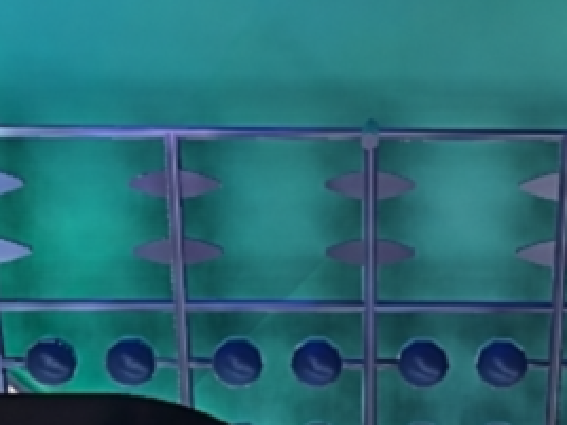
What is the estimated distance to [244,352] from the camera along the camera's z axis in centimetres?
13.9

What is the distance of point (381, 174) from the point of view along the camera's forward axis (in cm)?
13.0

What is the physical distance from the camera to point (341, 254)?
13.4 centimetres

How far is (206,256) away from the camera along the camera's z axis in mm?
137

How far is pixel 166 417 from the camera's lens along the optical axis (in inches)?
0.79

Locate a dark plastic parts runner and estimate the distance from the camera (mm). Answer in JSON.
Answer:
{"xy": [51, 362], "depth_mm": 143}

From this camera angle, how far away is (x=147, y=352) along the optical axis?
0.14m

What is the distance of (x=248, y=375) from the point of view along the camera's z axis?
0.14 meters

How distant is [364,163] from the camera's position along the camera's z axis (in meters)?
0.13
